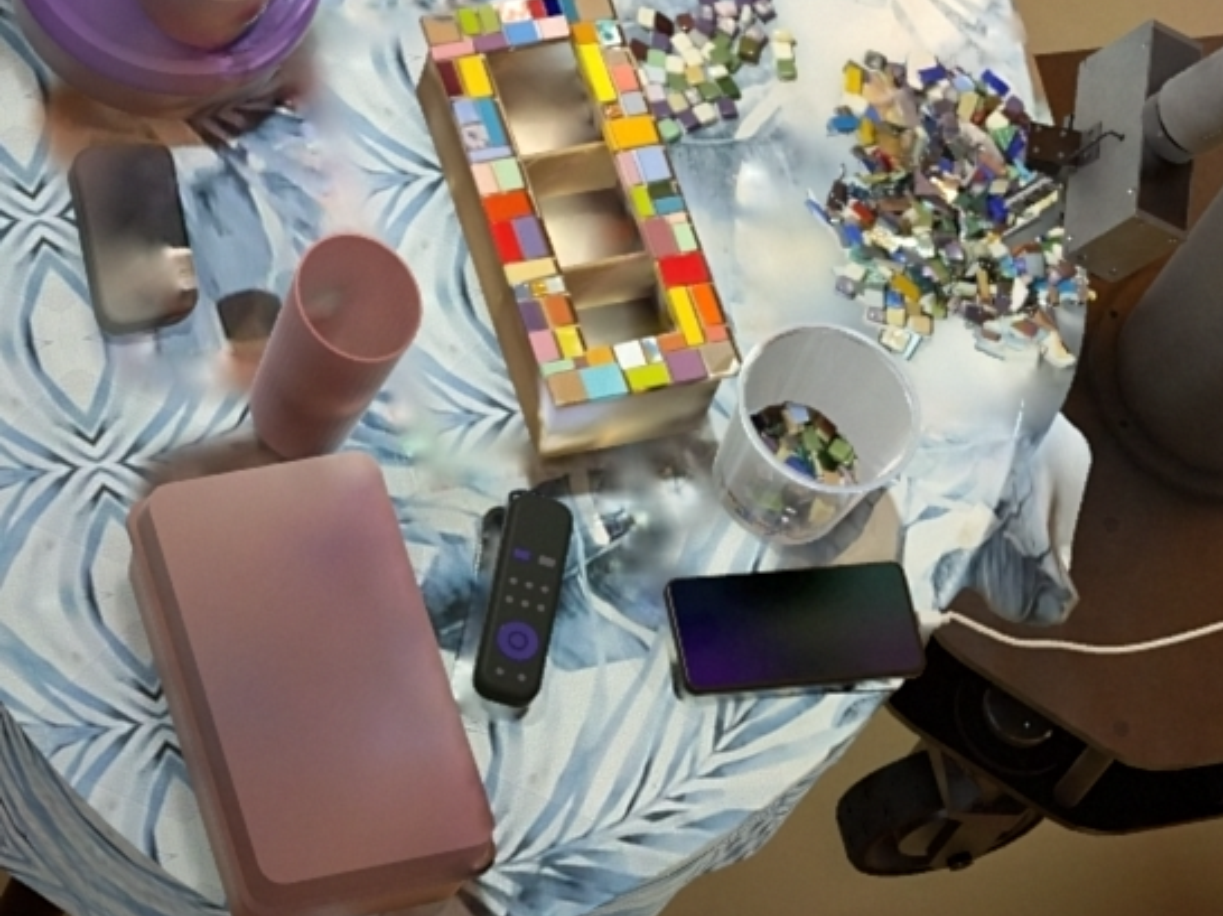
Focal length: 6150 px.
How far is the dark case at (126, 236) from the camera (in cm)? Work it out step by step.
Real span ≈ 6.6 cm
Endpoints: (80, 246), (185, 225)
Span in the image = √((185 − 80)² + (246 − 225)²) = 107 px
Distance = focal length × real span / span in the image = 6150 × 6.6 / 107 = 379.3 cm
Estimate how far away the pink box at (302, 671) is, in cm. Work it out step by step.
Real span ≈ 27.4 cm
Endpoints: (241, 470), (376, 913)
Span in the image = √((376 − 241)² + (913 − 470)²) = 463 px
Distance = focal length × real span / span in the image = 6150 × 27.4 / 463 = 364.0 cm
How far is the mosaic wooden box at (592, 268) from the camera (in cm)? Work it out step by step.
Real span ≈ 29.1 cm
Endpoints: (504, 2), (649, 438)
Span in the image = √((649 − 504)² + (438 − 2)²) = 459 px
Distance = focal length × real span / span in the image = 6150 × 29.1 / 459 = 389.9 cm
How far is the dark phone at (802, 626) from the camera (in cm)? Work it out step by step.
Real span ≈ 16.0 cm
Endpoints: (672, 638), (915, 617)
Span in the image = √((915 − 672)² + (638 − 617)²) = 244 px
Distance = focal length × real span / span in the image = 6150 × 16.0 / 244 = 403.3 cm
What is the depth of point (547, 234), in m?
3.799
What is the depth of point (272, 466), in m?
3.656
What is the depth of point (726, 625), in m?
3.796
